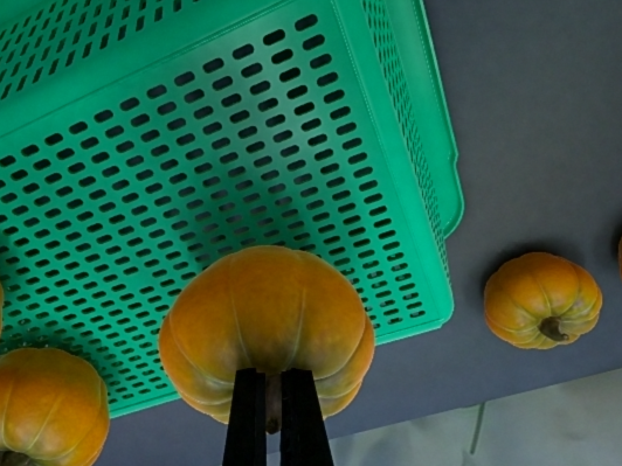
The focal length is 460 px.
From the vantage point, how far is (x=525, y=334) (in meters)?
0.357

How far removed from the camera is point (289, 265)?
0.517 ft

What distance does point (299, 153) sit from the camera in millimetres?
187

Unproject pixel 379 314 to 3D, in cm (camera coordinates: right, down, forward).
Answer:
(3.5, 4.2, 25.0)

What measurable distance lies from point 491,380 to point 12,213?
0.441 m

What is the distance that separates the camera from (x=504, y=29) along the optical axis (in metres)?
0.266

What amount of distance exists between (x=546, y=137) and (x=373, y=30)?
184 millimetres

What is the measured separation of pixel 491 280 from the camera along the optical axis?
14.66 inches

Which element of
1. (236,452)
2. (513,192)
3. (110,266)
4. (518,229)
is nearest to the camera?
(236,452)

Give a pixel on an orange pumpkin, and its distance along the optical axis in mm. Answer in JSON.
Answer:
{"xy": [525, 310], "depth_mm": 344}

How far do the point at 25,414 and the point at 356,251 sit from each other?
17.1 centimetres

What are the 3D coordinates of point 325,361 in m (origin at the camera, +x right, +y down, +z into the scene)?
(0.004, 0.041, 0.153)

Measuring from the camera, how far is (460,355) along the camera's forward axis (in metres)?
0.448

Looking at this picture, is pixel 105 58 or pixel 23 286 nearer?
pixel 105 58

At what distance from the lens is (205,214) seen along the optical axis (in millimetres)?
324

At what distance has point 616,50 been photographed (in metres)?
0.281

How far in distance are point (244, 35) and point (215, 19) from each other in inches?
0.44

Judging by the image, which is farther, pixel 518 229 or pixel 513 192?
pixel 518 229
